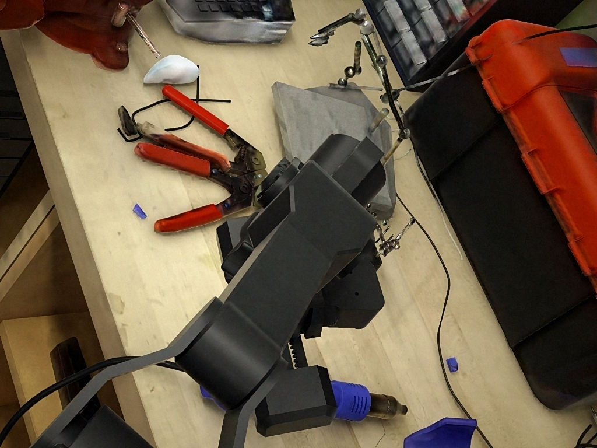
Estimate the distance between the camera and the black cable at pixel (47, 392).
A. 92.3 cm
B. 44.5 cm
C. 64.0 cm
A. 92.3 cm
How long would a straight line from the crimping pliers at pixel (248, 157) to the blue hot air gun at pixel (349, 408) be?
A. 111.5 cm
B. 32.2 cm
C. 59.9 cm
B. 32.2 cm
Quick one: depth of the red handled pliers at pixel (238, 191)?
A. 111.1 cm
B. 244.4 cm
A. 111.1 cm
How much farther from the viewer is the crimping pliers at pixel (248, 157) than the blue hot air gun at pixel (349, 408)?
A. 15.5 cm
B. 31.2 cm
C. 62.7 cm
A. 15.5 cm
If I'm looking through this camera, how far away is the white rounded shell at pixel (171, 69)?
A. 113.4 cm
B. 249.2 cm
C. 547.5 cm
A. 113.4 cm
